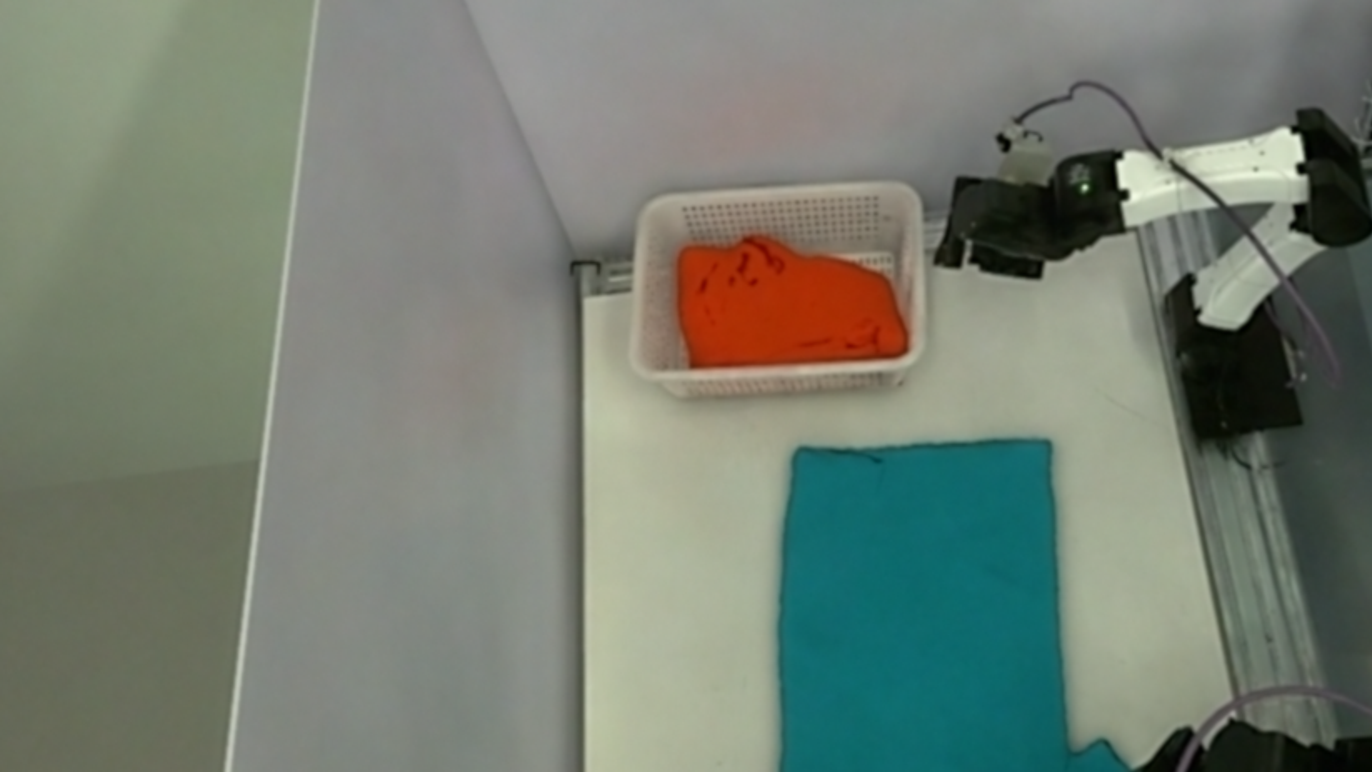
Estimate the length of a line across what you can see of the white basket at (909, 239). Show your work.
Real size ≈ 34.9 cm
Edge pixels: (631, 297), (924, 282)
Size in pixels = sqrt((924 - 631)^2 + (297 - 282)^2) = 293 px
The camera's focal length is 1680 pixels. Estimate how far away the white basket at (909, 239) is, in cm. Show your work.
Depth = focal length * real size / size in pixels = 1680 * 34.9 / 293 = 200.1 cm
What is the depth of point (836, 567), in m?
1.90
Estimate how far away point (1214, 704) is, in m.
1.80
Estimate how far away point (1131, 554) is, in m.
1.89
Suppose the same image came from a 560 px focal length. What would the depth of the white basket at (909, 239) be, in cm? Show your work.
Depth = focal length * real size / size in pixels = 560 * 34.9 / 293 = 66.7 cm
